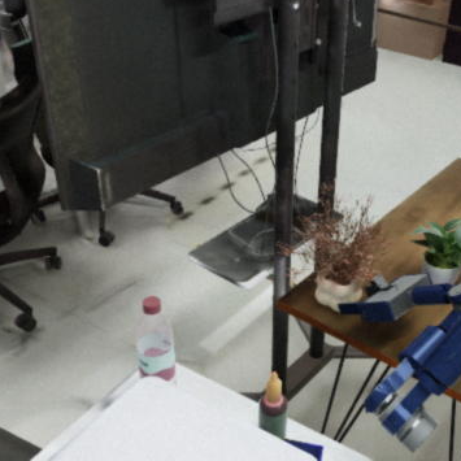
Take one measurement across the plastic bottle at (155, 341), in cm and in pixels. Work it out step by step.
True size ≈ 6.4 cm
Endpoints: (136, 343), (172, 340)
Size in the image = √((172 − 136)² + (343 − 340)²) = 36 px
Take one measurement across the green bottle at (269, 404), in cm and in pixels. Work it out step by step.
True size ≈ 5.2 cm
Endpoints: (258, 404), (288, 405)
Size in the image = √((288 − 258)² + (405 − 404)²) = 30 px
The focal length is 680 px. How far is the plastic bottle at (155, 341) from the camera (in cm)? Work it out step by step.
Distance = focal length × true size / size in the image = 680 × 6.4 / 36 = 120.9 cm
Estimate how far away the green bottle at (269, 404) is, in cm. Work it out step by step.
Distance = focal length × true size / size in the image = 680 × 5.2 / 30 = 117.9 cm
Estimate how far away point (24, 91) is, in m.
2.20
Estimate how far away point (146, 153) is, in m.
1.49
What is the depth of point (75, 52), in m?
1.28
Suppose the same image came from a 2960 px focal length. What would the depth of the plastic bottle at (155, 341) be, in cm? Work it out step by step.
Distance = focal length × true size / size in the image = 2960 × 6.4 / 36 = 526.2 cm
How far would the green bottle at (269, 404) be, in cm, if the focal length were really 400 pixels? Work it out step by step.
Distance = focal length × true size / size in the image = 400 × 5.2 / 30 = 69.3 cm
